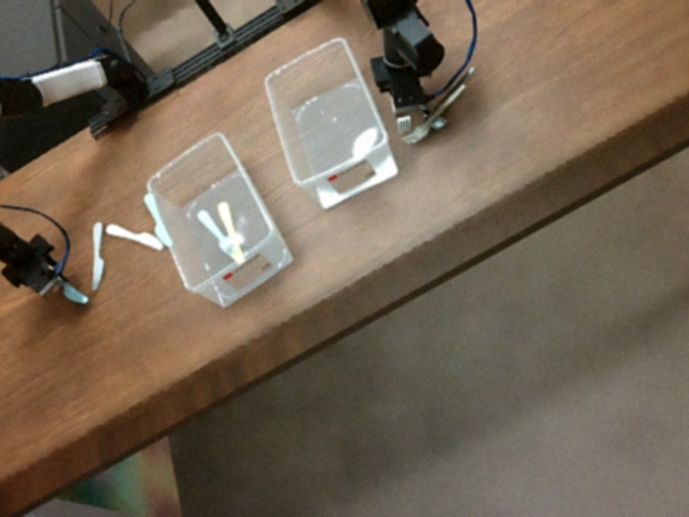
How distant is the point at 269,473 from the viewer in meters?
1.832

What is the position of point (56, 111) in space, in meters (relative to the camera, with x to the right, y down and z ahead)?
(-0.819, -0.420, 1.868)

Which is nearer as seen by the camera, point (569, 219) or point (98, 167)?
point (98, 167)

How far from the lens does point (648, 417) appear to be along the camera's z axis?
150.5 cm

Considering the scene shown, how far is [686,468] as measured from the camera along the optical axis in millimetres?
1423

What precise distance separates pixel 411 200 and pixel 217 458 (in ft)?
3.818

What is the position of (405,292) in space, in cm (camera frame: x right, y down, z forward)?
(10.1, 5.6, 104.8)

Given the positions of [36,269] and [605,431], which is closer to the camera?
[36,269]

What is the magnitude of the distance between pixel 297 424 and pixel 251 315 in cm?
81.3

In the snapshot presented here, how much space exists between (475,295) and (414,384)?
312 mm

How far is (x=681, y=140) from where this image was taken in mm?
980

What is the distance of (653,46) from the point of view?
1.082 metres

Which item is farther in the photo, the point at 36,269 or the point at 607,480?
the point at 607,480

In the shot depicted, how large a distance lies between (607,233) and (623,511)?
737 mm

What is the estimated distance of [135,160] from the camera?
1.494m

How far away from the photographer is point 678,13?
43.07 inches

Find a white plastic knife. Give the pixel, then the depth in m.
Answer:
(119, 231), 1.382 m

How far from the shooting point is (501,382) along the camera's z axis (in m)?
1.686

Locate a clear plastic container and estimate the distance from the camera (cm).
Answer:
[316,108], 133.5 cm
